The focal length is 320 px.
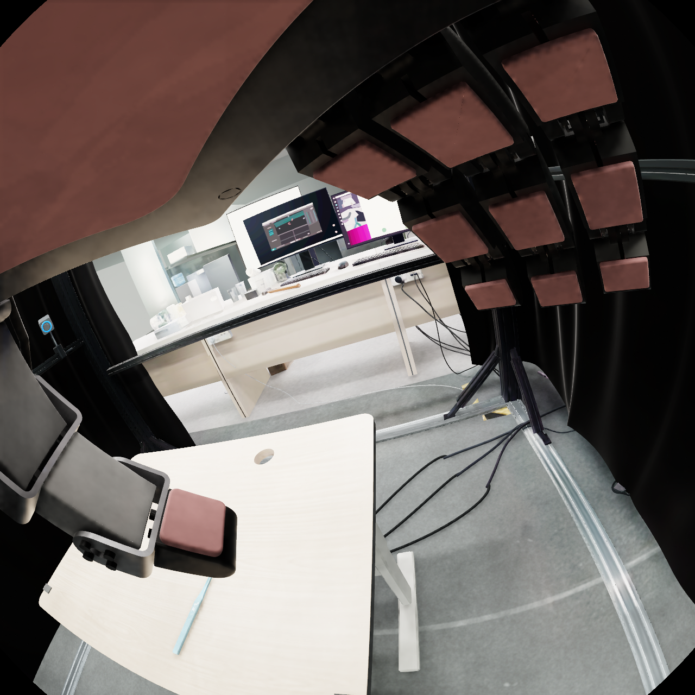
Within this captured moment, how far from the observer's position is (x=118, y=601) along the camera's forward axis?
13.30 inches

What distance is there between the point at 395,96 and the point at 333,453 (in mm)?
599

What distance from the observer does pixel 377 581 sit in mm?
840

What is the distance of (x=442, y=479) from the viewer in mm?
1150

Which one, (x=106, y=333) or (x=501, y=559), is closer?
(x=501, y=559)

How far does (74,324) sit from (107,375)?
35.0 cm

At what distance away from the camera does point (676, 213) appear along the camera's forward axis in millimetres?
342

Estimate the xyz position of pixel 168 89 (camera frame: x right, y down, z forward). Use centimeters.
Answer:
(-1.6, -2.4, 1.9)

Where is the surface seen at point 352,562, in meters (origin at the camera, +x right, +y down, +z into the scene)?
(0.007, 0.296, 0.366)

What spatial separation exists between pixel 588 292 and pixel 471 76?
3.203ft

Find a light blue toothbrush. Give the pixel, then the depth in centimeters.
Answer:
(190, 618), 30.7 centimeters

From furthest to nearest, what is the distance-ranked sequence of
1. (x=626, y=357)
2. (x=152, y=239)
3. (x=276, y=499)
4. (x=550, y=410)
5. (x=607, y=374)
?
(x=550, y=410)
(x=607, y=374)
(x=626, y=357)
(x=276, y=499)
(x=152, y=239)

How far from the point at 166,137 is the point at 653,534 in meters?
1.254

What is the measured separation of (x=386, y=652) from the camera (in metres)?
0.599

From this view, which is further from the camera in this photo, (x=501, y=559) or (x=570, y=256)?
(x=501, y=559)

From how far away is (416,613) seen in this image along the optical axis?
2.222ft

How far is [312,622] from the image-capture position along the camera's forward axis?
292mm

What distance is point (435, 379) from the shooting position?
1.801 metres
